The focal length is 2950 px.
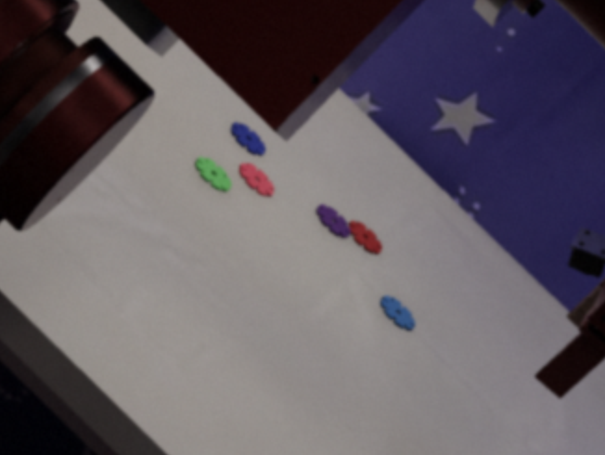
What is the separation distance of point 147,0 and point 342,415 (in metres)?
0.57

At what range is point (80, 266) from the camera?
194.7cm

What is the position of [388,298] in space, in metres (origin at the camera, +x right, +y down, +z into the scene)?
(0.065, 0.053, 2.224)

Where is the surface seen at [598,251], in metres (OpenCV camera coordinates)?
(0.201, 0.016, 2.000)

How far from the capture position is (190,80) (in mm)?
2263

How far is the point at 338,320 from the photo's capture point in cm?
214.7

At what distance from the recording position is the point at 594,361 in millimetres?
1998

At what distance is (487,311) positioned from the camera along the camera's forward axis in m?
2.33

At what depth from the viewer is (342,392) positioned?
2071 mm

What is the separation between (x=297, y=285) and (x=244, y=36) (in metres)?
0.62

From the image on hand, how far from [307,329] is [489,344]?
23.8 cm

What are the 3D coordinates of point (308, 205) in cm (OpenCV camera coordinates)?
(0.5, -1.7, 225.0)

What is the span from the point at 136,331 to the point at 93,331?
4.5 cm

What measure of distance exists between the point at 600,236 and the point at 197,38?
552 mm

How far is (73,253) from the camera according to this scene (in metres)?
1.95

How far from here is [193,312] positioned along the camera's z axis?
200.7cm

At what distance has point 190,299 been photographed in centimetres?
201.6

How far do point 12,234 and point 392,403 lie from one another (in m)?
0.34
